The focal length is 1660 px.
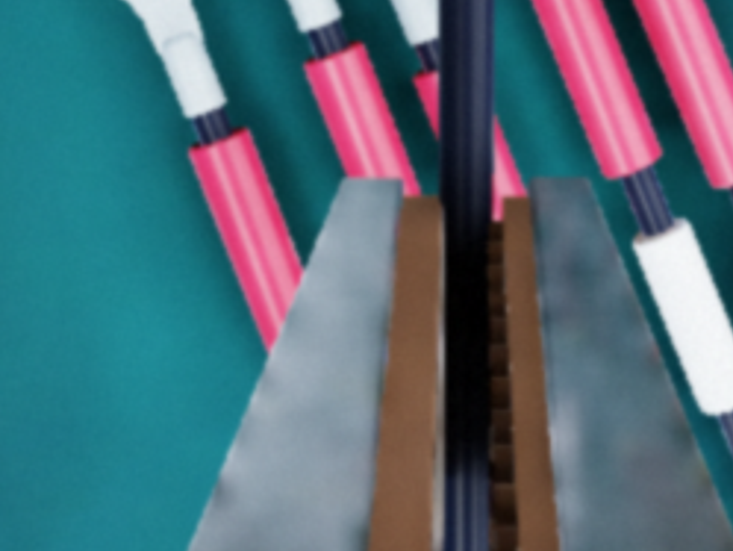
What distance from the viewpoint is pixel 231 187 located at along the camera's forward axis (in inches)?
7.88

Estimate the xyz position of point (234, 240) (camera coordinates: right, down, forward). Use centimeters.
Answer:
(-1.6, -0.4, 20.2)

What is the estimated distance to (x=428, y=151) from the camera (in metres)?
0.207

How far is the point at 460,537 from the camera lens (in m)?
0.124

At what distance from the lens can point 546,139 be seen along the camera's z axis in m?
0.207

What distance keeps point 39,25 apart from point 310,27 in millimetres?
33

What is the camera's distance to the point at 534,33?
0.204m

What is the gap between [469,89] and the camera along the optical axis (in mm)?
116

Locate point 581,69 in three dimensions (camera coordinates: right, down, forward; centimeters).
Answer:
(2.6, -2.5, 19.8)

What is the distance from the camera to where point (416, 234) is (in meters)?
0.114

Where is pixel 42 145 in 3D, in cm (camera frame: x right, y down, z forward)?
(-4.0, -1.6, 20.6)

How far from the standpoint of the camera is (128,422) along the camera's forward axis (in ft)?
0.706

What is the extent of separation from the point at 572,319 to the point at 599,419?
1.2 centimetres

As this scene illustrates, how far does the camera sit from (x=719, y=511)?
8.0cm
